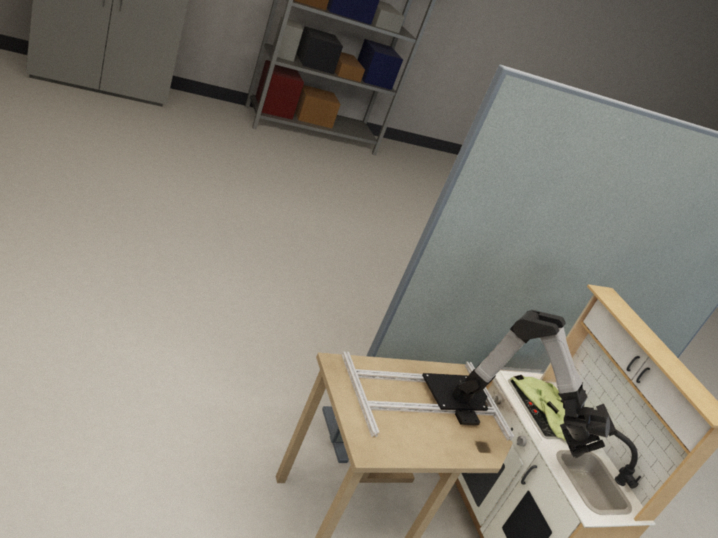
Depth estimate for the spot at (183, 458), please.

7.6 feet

Depth estimate for the spot at (332, 511), please.

6.3 feet

Depth estimate for the spot at (479, 384), please.

6.8 feet

Depth estimate for the spot at (145, 480), please.

7.2 feet

Depth estimate for the spot at (166, 523), please.

6.9 feet

Depth estimate for the spot at (131, 534), please.

6.7 feet

From the camera's point of view, is the spot at (639, 377) more than 3.1 feet away? True or false?

true

